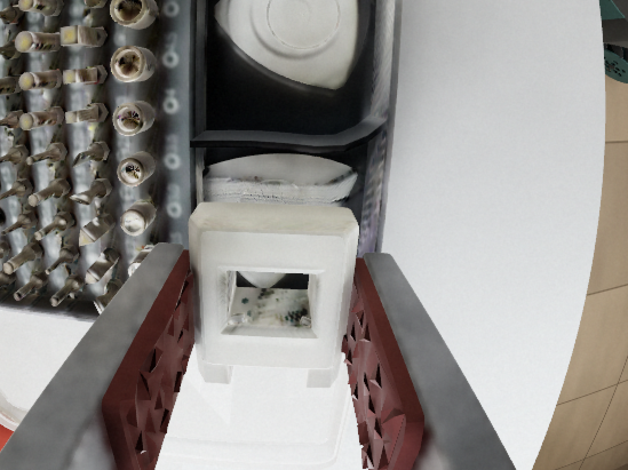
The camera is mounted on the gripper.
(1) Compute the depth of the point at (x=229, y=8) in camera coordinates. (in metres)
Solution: 0.081
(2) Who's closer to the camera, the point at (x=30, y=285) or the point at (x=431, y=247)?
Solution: point at (x=30, y=285)
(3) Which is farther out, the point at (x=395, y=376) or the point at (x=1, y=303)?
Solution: point at (x=1, y=303)
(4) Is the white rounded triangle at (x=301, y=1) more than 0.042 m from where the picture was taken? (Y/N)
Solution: Y
